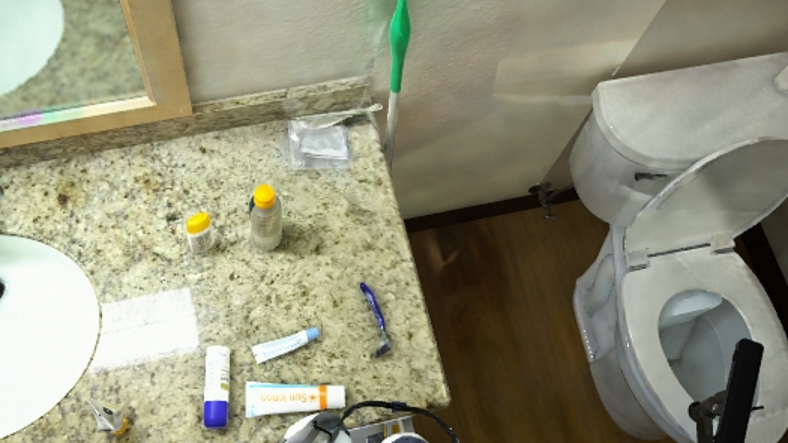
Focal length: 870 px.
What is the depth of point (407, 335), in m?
1.426
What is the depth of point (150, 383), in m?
1.368
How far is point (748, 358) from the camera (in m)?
1.203
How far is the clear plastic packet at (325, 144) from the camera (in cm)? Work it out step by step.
True size ≈ 10.6 cm
Edges: (290, 144), (349, 144)
Size in the image = 349 - 290 = 59 px
Depth = focal length · true size / size in the image = 870 · 10.6 / 59 = 156.3 cm
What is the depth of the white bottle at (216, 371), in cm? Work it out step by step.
True size ≈ 8.2 cm
Edges: (216, 345), (216, 399)
Size in the image = 399 - 345 = 54 px
Depth = focal length · true size / size in the image = 870 · 8.2 / 54 = 132.1 cm
